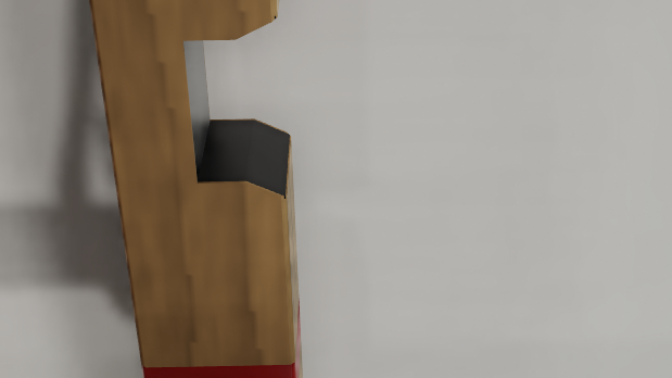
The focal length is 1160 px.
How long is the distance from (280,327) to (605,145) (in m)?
0.06

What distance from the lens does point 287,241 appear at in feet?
0.28

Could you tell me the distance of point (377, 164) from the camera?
0.429ft

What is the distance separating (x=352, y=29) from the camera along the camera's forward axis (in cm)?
12.3

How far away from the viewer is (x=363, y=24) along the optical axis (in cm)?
12.3

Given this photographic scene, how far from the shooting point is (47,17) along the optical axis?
0.12m

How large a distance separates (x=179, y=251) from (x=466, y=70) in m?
0.05

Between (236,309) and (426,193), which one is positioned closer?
(236,309)

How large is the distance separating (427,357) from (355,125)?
33 millimetres

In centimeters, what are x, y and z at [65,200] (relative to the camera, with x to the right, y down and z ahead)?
(-3.1, 0.1, 13.3)

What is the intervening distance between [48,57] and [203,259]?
4.9 cm

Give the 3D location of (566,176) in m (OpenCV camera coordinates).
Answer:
(0.026, -0.001, 0.131)

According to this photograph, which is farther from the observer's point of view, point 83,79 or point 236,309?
point 83,79

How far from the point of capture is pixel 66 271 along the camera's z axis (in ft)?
0.45

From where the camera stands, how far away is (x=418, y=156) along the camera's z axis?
0.427 ft

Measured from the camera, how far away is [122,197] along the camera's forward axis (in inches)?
3.23

